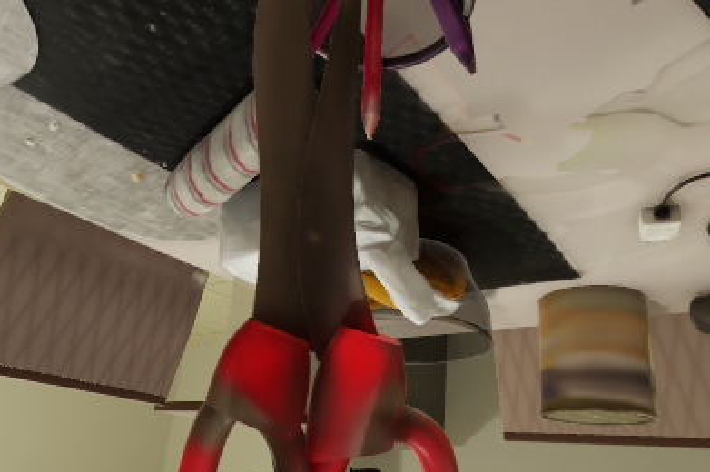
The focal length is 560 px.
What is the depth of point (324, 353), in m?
0.160
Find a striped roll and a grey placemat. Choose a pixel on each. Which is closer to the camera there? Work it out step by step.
Striped roll: pixel (209, 173), depth ≈ 52.8 cm
Grey placemat: pixel (91, 164), depth ≈ 64.4 cm
Depths: 52.8 < 64.4
Closer: striped roll
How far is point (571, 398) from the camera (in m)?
0.823
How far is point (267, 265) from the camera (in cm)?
15.7
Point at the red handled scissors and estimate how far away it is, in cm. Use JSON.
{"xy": [315, 182], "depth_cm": 15.1}
